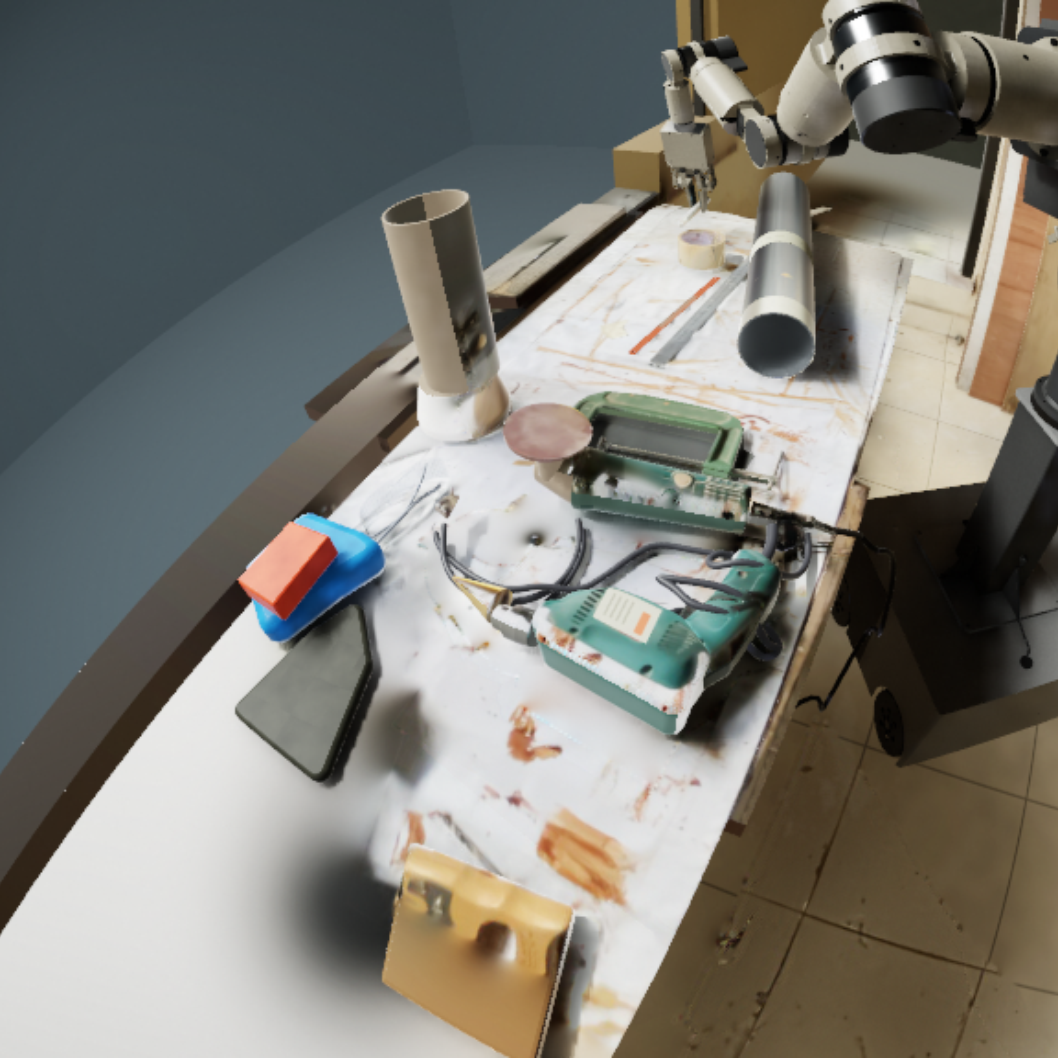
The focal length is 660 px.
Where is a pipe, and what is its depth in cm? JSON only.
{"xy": [428, 270], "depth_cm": 67.2}
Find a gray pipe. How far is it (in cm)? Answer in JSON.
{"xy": [777, 254], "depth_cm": 92.7}
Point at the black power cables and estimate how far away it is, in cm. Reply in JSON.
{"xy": [568, 574], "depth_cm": 67.1}
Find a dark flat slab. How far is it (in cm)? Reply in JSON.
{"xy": [313, 737], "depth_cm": 55.7}
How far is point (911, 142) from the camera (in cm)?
54.1
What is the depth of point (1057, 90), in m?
0.47
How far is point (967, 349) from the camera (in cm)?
194.0
